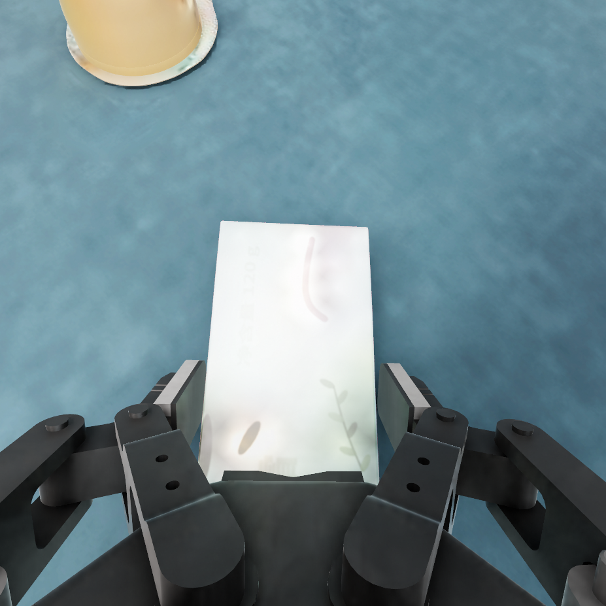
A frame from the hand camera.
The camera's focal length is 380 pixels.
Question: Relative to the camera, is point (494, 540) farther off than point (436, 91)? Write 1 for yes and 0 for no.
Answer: 0

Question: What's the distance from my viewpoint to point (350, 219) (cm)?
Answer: 19.7

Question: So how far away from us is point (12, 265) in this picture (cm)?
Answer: 18.4

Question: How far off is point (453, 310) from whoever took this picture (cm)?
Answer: 18.5

